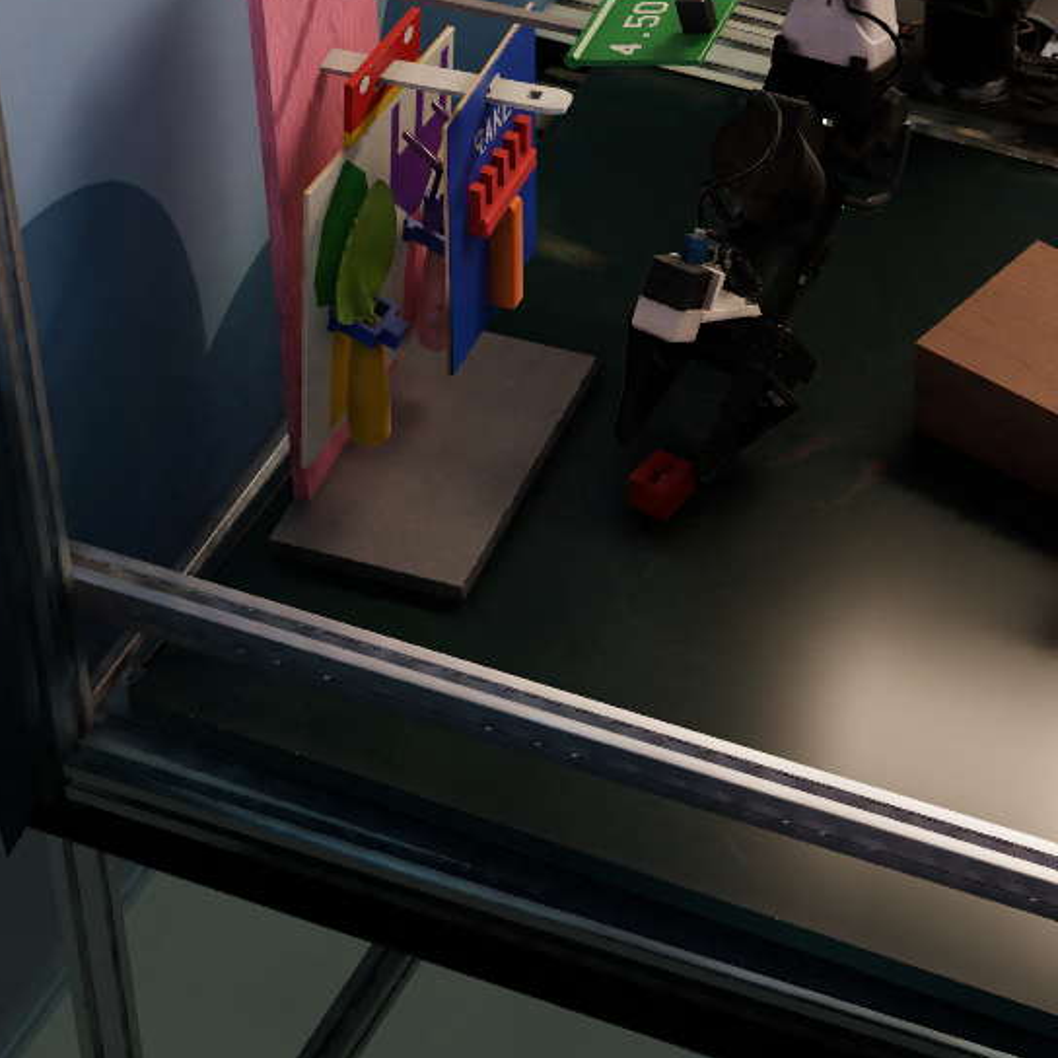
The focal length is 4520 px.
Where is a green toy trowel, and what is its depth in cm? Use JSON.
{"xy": [370, 275], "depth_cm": 274.0}
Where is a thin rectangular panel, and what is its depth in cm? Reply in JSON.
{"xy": [479, 137], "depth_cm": 265.2}
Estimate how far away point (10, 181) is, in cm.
246.8
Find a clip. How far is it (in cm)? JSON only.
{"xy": [389, 337], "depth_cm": 273.3}
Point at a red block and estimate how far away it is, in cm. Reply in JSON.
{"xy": [654, 479], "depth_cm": 282.3}
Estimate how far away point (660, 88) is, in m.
3.155
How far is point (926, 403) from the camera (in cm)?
285.4
